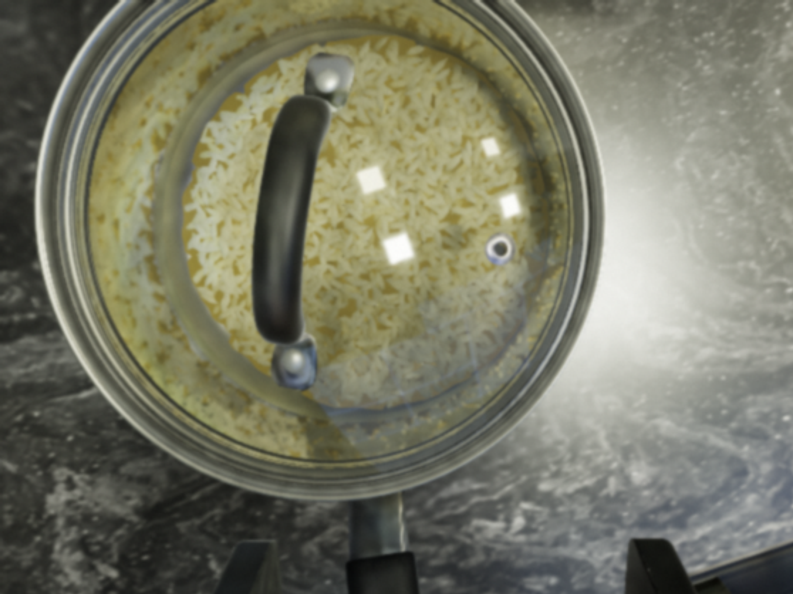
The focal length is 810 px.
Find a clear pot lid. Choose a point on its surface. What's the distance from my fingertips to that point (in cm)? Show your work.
Where the fingertips would meet: pixel (455, 572), depth: about 14.4 cm
Clear pot lid: pixel (206, 228), depth: about 23.9 cm
Forward = object depth - fingertip depth = 23.9 - 14.4 = 9.5 cm
Right of the fingertips: about -7.3 cm
Down from the fingertips: about -7.4 cm
Distance = sqrt(forward^2 + right^2 + down^2) = sqrt(9.5^2 + (-7.3)^2 + (-7.4)^2) = 14.1 cm
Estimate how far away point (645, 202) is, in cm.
34.4
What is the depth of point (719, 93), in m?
0.339
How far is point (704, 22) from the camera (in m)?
0.335
